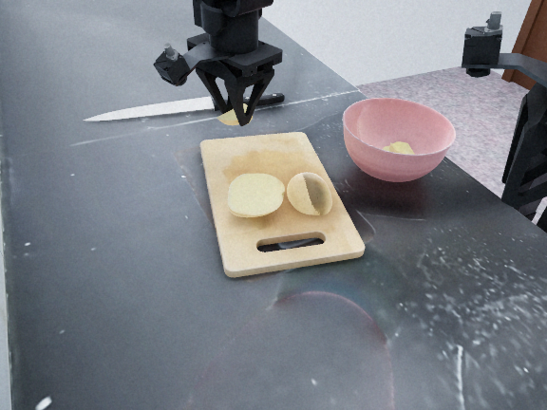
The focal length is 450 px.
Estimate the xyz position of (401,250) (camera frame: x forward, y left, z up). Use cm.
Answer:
(51.2, -14.9, -5.2)

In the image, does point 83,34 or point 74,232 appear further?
point 83,34

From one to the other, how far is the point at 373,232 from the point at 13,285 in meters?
0.393

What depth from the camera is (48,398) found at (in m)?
0.372

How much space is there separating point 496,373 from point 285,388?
19.3 centimetres

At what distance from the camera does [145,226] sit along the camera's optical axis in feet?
1.737

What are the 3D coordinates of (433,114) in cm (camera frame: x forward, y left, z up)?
(62.3, -22.7, 12.9)

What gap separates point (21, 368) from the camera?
39.1 centimetres

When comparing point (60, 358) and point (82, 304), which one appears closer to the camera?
point (60, 358)

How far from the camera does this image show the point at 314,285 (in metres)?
0.469

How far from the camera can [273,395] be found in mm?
377

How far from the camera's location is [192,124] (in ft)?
2.324

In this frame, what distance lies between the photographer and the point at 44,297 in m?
0.448

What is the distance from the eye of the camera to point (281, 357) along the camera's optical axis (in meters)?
0.405

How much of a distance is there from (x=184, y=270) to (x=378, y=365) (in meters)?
0.220

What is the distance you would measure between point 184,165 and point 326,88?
0.340m

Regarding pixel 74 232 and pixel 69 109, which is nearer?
pixel 74 232
